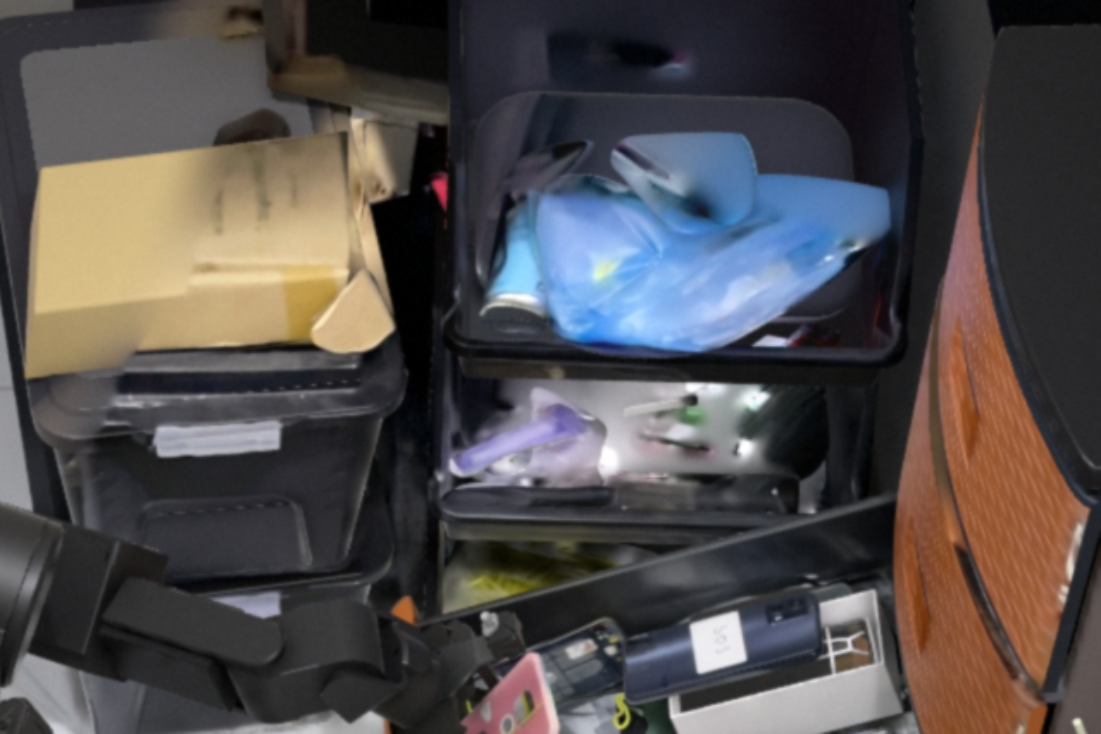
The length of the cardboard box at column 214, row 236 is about 0.8ft.
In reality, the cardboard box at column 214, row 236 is 0.6ft wide.
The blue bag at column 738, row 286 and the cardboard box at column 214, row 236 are 1.4ft apart.
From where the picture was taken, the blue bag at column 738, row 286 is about 11.2ft away.
